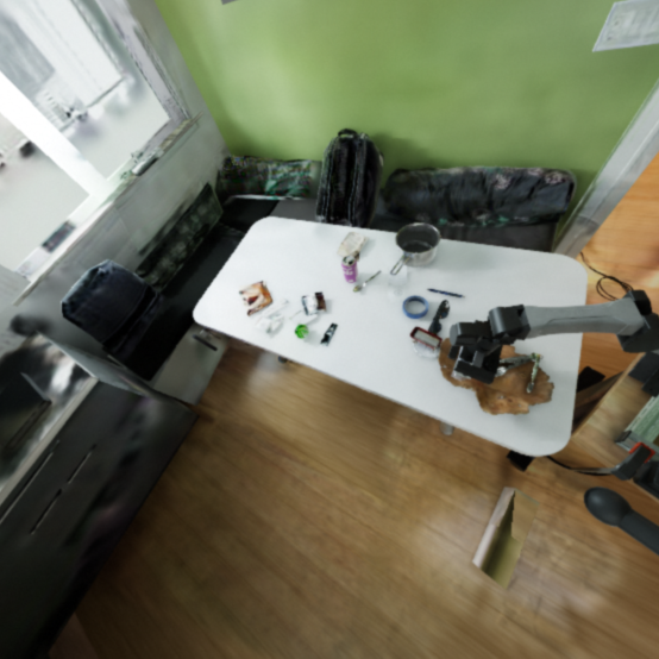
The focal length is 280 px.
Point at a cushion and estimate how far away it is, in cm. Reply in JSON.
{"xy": [239, 176], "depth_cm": 204.8}
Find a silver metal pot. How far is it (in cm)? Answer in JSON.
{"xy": [410, 242], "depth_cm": 126.3}
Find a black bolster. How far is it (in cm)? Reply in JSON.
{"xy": [503, 195], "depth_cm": 133.2}
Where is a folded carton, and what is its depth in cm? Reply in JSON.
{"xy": [500, 560], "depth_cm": 109.9}
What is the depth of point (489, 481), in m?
1.34
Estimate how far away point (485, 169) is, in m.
1.36
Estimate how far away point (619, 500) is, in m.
0.38
